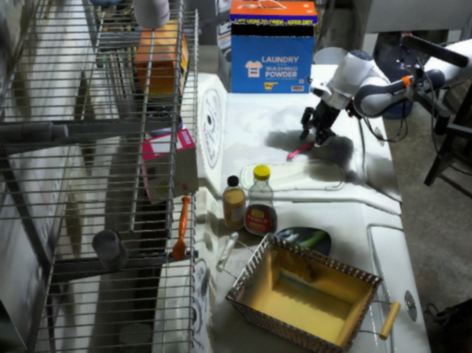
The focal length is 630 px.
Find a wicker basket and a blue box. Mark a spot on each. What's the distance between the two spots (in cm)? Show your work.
Wicker basket: at (340, 297), depth ≈ 163.5 cm
Blue box: at (282, 37), depth ≈ 205.0 cm
Gap in the image plane ≈ 78.4 cm
Depth gap = 205.0 - 163.5 = 41.5 cm
Distance = √(gap in the image plane² + depth gap²) = √(78.4² + 41.5²) = 88.7 cm
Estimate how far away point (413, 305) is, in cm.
170.1
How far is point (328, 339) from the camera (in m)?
1.555
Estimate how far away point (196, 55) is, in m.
1.847
